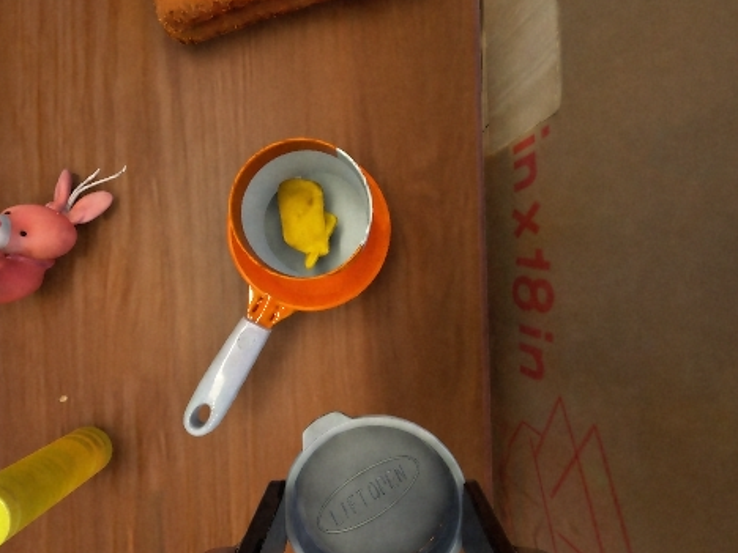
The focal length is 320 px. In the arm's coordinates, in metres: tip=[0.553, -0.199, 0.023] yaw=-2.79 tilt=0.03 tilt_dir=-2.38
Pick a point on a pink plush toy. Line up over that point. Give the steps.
Pink plush toy: pixel (10, 263)
Spot straight below the gripper: (367, 404)
Error right in the picture: about -0.195 m
Error up in the picture: about 0.089 m
Picture right, in the arm's axes = (cos(yaw), sin(yaw)) = (cos(-2.79), sin(-2.79)) = (-0.939, -0.344)
Picture up, in the arm's axes = (-sin(yaw), cos(yaw)) = (0.344, -0.939)
Move = error right * picture right + error up * picture up = -0.195 * (-0.939, -0.344) + 0.089 * (0.344, -0.939) = (0.214, -0.016) m
New position = tip + move = (0.553, -0.199) + (0.214, -0.016) = (0.767, -0.215) m
Distance to move = sqrt(0.214^2 + (-0.016)^2) = 0.215 m
Lined up before the move (within 0.02 m)? 0.215 >= 0.02, so no
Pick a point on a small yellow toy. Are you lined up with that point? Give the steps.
Small yellow toy: pixel (300, 192)
Spot straight below the gripper: (367, 404)
Error right in the picture: about -0.038 m
Error up in the picture: about 0.129 m
Picture right, in the arm's axes = (cos(yaw), sin(yaw)) = (cos(-2.79), sin(-2.79)) = (-0.939, -0.344)
Picture up, in the arm's axes = (-sin(yaw), cos(yaw)) = (0.344, -0.939)
Move = error right * picture right + error up * picture up = -0.038 * (-0.939, -0.344) + 0.129 * (0.344, -0.939) = (0.080, -0.108) m
New position = tip + move = (0.553, -0.199) + (0.080, -0.108) = (0.633, -0.307) m
Distance to move = sqrt(0.080^2 + (-0.108)^2) = 0.134 m
Lined up (within 0.02 m)? 0.134 >= 0.02, so no
